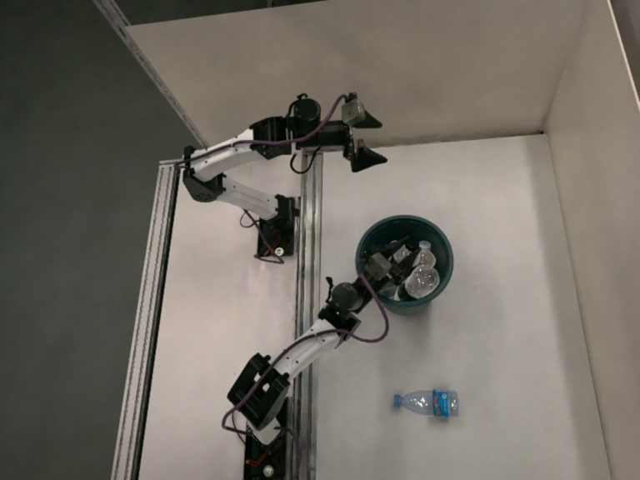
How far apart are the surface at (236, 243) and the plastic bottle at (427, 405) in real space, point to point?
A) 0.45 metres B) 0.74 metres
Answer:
B)
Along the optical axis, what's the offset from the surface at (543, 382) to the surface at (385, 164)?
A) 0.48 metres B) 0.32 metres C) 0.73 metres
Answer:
B)
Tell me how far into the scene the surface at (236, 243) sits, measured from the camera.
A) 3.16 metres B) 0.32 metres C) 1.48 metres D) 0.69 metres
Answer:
C)
